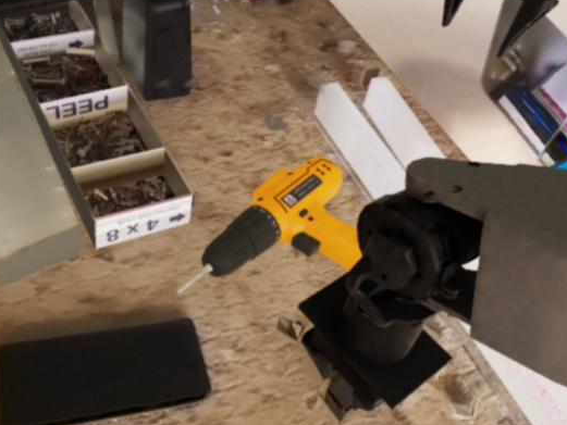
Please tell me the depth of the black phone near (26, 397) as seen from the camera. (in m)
0.538

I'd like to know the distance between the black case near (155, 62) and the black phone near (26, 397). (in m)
0.392

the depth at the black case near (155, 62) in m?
0.765

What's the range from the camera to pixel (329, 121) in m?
0.820

